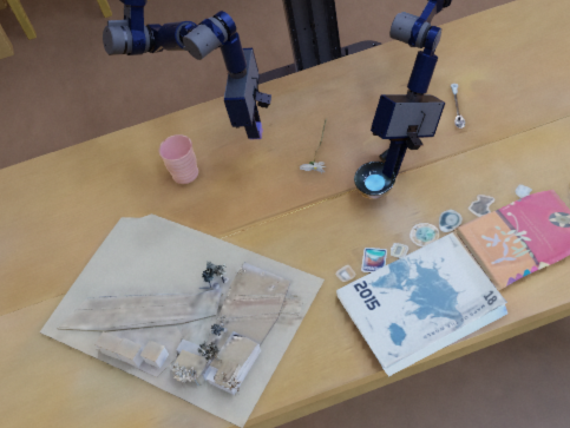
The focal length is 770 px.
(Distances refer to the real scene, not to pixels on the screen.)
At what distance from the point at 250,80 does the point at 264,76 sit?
3.116 ft

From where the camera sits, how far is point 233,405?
4.962 feet

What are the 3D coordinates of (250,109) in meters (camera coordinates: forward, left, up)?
(1.633, 0.072, 0.222)

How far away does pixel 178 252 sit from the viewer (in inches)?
68.52

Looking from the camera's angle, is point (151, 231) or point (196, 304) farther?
point (151, 231)

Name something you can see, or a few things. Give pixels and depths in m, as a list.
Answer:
- pink ribbed cup (178, 166): 1.795 m
- white book (434, 294): 1.552 m
- dark bowl (368, 184): 1.708 m

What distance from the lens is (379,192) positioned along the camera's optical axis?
5.532ft

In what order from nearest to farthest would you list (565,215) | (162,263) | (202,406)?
1. (202,406)
2. (565,215)
3. (162,263)

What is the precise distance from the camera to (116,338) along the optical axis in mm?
1588

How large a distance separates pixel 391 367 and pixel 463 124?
658 millimetres

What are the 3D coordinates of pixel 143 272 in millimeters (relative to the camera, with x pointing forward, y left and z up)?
(1724, 311, -130)

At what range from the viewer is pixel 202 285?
5.513ft

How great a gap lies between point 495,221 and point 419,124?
0.264m

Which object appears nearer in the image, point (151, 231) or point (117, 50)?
point (117, 50)

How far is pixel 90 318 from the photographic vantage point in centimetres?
166.9

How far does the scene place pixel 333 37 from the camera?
7.638 ft

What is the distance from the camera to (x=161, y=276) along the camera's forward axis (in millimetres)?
1711

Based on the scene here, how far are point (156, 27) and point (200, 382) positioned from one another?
0.772 m
